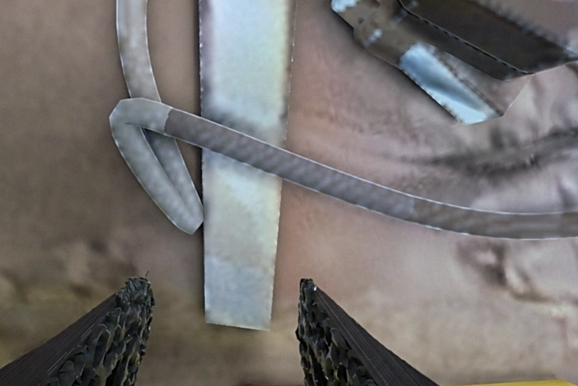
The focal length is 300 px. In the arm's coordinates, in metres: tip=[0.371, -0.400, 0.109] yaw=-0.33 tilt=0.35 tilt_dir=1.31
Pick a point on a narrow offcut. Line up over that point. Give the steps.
Narrow offcut: pixel (243, 8)
Where the gripper would land: (227, 277)
Offset right in the picture ≈ 0.002 m
Offset up in the picture ≈ 0.093 m
Picture right, in the arm's axes = (cos(yaw), sin(yaw)) = (cos(-0.33), sin(-0.33)) = (0.946, -0.324)
Picture up, in the arm's axes = (-sin(yaw), cos(yaw)) = (0.324, 0.946)
Move = offset right × picture right + offset up × picture up = 0.002 × (0.946, -0.324) + 0.093 × (0.324, 0.946) = (0.032, 0.087) m
Target = tip + move = (0.371, -0.400) + (0.032, 0.087) = (0.403, -0.313) m
Length of the move = √(0.032² + 0.087²) = 0.093 m
Lined up before moving (within 0.02 m)? 0.093 ≥ 0.02, so no
